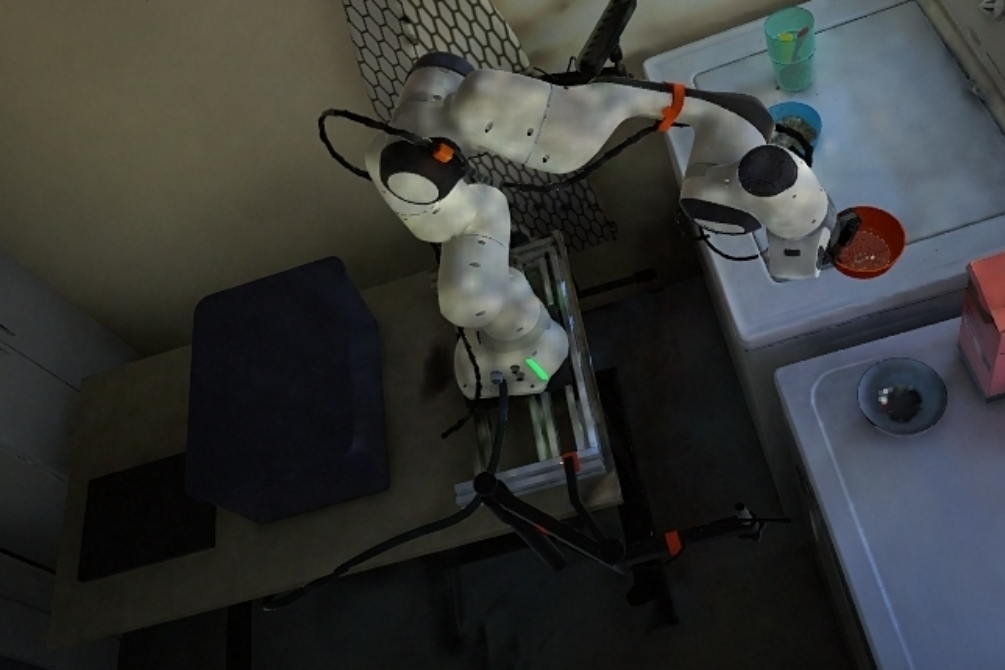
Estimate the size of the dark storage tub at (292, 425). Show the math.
Actual size ≈ 47.1 cm
Edges: (271, 275), (290, 516)
Size in the image = sqrt((290 - 271)^2 + (516 - 275)^2) = 242 px
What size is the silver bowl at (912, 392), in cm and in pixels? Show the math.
Actual size ≈ 11.7 cm
Edges: (873, 424), (931, 367)
Size in the image = sqrt((931 - 873)^2 + (424 - 367)^2) = 81 px
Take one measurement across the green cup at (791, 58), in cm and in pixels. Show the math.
Actual size ≈ 14.9 cm
Edges: (788, 8), (794, 90)
Size in the image = sqrt((794 - 788)^2 + (90 - 8)^2) = 82 px
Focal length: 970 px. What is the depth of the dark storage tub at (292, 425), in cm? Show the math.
Depth = focal length * actual size / size in the image = 970 * 47.1 / 242 = 188.8 cm
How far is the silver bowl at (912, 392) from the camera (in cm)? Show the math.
Depth = focal length * actual size / size in the image = 970 * 11.7 / 81 = 140.1 cm
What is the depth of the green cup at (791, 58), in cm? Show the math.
Depth = focal length * actual size / size in the image = 970 * 14.9 / 82 = 176.3 cm
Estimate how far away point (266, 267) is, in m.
2.421
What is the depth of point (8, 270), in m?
2.199
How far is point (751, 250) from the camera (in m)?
1.658
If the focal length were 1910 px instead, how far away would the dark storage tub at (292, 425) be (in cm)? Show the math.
Depth = focal length * actual size / size in the image = 1910 * 47.1 / 242 = 371.7 cm
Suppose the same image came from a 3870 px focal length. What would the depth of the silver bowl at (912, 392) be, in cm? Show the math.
Depth = focal length * actual size / size in the image = 3870 * 11.7 / 81 = 559.0 cm
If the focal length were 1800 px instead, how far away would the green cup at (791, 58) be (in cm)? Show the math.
Depth = focal length * actual size / size in the image = 1800 * 14.9 / 82 = 327.1 cm
